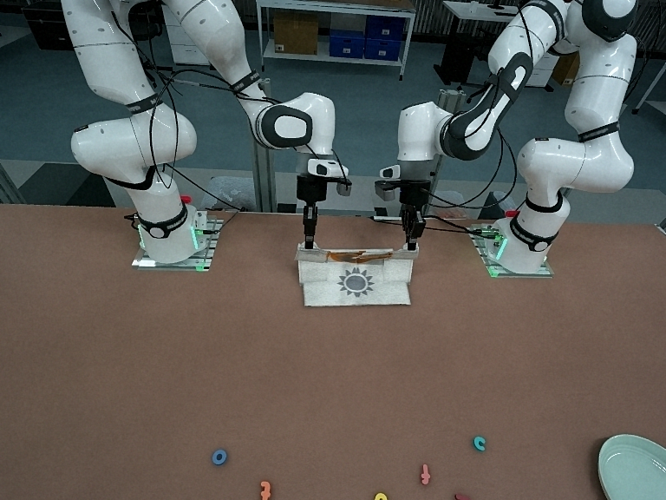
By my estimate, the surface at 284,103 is 778mm from the camera.
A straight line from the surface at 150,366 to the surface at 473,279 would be 887mm long.
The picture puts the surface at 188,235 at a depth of 994mm.
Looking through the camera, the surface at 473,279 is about 1058mm away.
